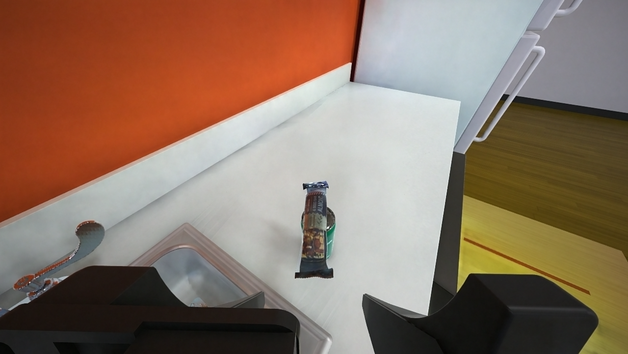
dist the spot at column 459, row 140 to the spot at column 556, row 306 (centimeters): 128
more remote of the faucet handle located at column 89, row 241 and the spot at column 556, row 306: faucet handle located at column 89, row 241
the spot at column 459, row 140 depth (from camera) (centimeters): 105
